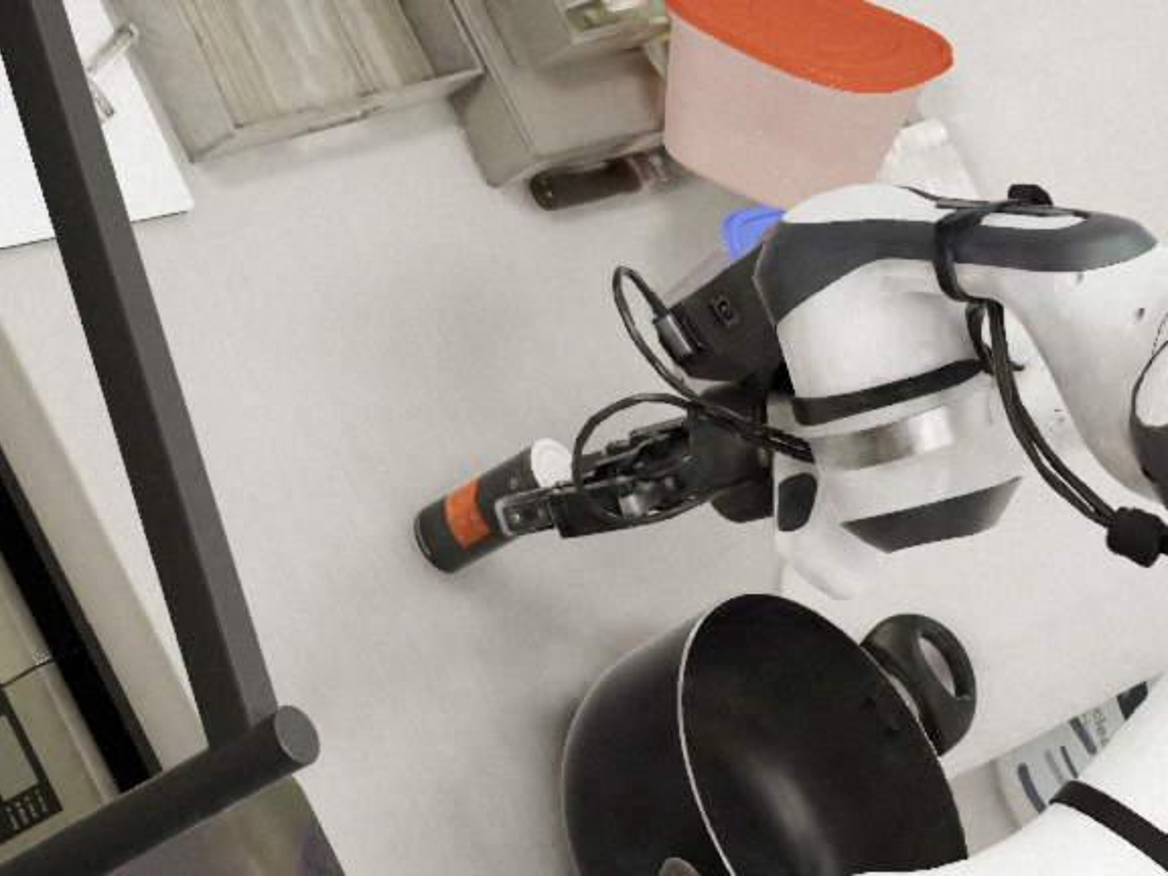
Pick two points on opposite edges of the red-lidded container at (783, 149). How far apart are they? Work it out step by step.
Actual size ≈ 13.4 cm
Edge pixels: (667, 95), (887, 153)
Apparent size = √((887 - 667)² + (153 - 95)²) = 228 px
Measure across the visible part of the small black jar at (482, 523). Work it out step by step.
Actual size ≈ 4.1 cm
Edge pixels: (460, 485), (498, 551)
Apparent size = √((498 - 460)² + (551 - 485)²) = 76 px
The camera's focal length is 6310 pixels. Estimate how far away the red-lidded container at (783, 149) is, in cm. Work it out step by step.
Distance from the camera = focal length × actual size / apparent size = 6310 × 13.4 / 228 = 370.9 cm
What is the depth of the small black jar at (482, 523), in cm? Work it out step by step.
Distance from the camera = focal length × actual size / apparent size = 6310 × 4.1 / 76 = 340.4 cm
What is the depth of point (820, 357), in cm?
313.4
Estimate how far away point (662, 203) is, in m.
3.757
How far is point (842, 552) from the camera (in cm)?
324.8
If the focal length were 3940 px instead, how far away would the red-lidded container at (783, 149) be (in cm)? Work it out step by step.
Distance from the camera = focal length × actual size / apparent size = 3940 × 13.4 / 228 = 231.6 cm
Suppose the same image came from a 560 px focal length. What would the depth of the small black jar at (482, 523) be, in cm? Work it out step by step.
Distance from the camera = focal length × actual size / apparent size = 560 × 4.1 / 76 = 30.2 cm
